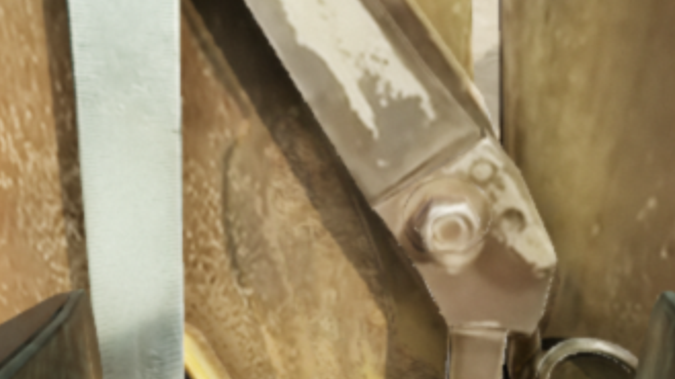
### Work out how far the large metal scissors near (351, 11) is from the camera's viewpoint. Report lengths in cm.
18.2

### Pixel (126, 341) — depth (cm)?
22.3

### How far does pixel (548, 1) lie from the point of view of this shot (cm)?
19.0

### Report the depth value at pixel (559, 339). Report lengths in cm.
23.2

